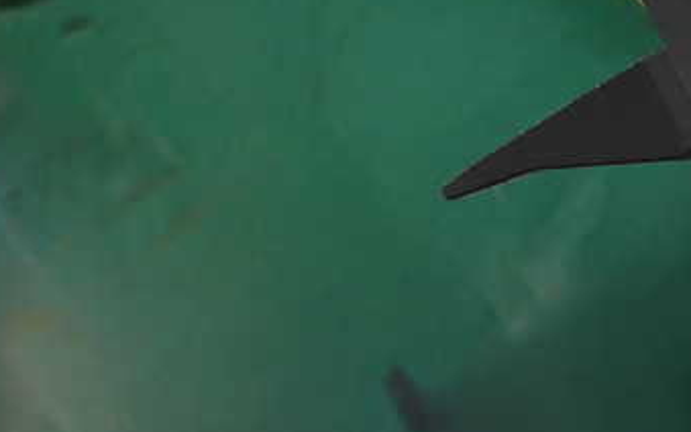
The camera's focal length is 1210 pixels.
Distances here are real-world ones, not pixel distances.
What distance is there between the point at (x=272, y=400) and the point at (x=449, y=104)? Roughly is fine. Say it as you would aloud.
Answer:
Twelve inches.
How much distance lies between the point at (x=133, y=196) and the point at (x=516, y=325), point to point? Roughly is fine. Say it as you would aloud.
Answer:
Fourteen inches.
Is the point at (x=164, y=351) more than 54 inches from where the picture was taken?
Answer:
Nope.
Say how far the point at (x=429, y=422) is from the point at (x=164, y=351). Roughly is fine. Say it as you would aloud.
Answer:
Nine inches.
